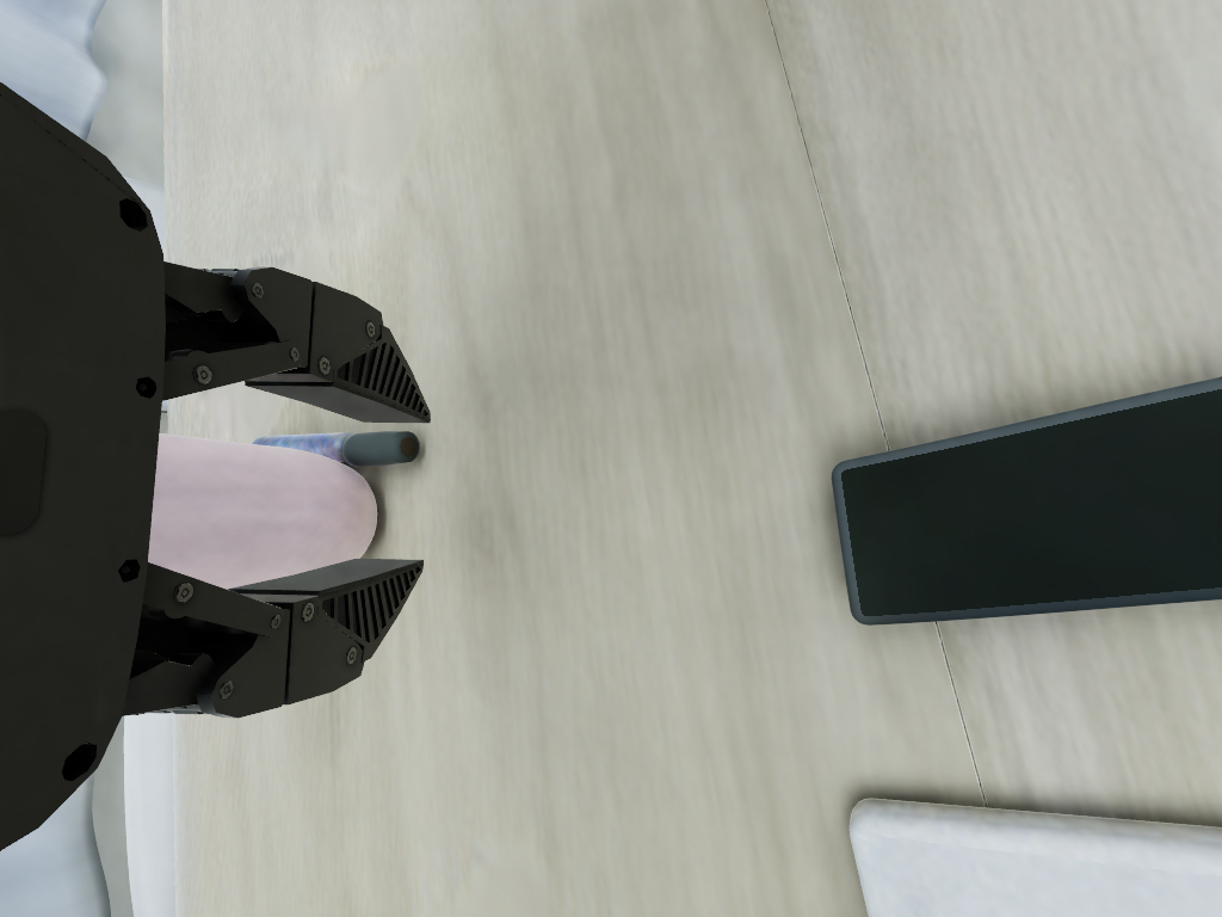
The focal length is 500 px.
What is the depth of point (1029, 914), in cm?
12.0
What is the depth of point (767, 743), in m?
0.165
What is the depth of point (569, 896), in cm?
19.7
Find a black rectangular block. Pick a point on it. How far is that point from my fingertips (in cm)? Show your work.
Where the fingertips would meet: at (396, 490), depth ≈ 20.0 cm
Black rectangular block: at (985, 551), depth ≈ 11.3 cm
Forward = object depth - fingertip depth = 11.3 - 20.0 = -8.7 cm
Right of the fingertips ≈ 17.1 cm
Down from the fingertips ≈ 0.8 cm
Distance = √(forward² + right² + down²) = √((-8.7)² + 17.1² + 0.8²) = 19.2 cm
